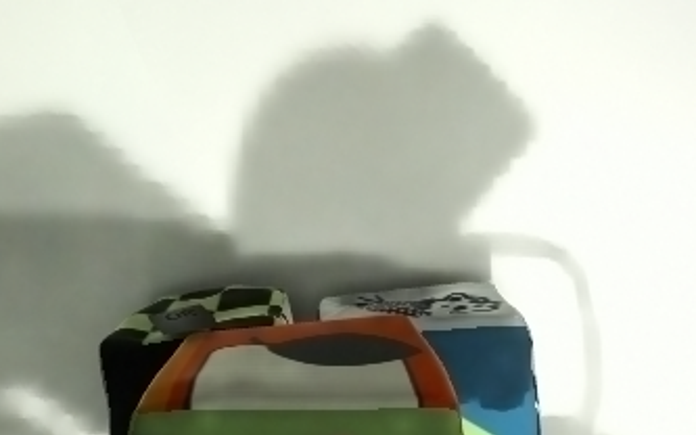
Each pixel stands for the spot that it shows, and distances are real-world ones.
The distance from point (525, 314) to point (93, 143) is 23 cm.
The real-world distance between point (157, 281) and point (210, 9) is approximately 14 cm.
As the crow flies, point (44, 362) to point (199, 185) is 12 cm.
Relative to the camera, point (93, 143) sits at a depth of 29 cm.
